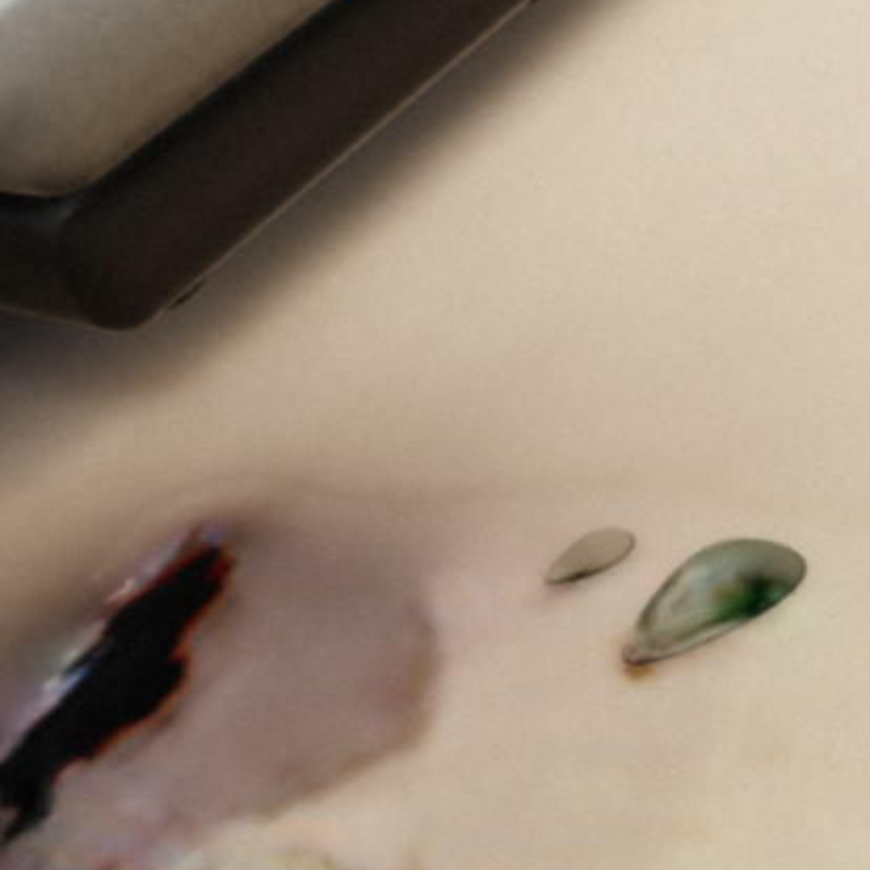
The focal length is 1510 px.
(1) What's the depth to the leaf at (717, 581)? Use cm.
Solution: 50.4
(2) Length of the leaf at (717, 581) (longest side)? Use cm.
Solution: 6.5
